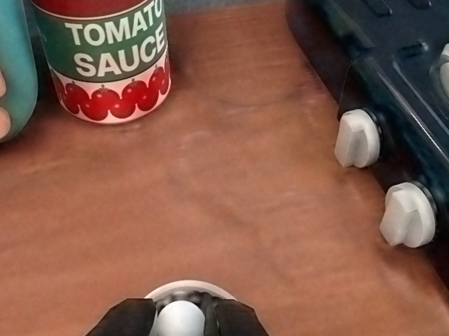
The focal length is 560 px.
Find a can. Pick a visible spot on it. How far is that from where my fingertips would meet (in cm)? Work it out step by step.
Where the fingertips would meet: at (183, 330), depth ≈ 16.2 cm
Can: at (98, 9), depth ≈ 25.0 cm
Forward = object depth - fingertip depth = 25.0 - 16.2 = 8.8 cm
Right of the fingertips ≈ -4.3 cm
Down from the fingertips ≈ -12.1 cm
Distance = sqrt(forward^2 + right^2 + down^2) = sqrt(8.8^2 + (-4.3)^2 + (-12.1)^2) = 15.6 cm
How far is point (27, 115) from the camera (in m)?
0.29
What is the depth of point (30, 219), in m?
0.27
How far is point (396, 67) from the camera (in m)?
0.27
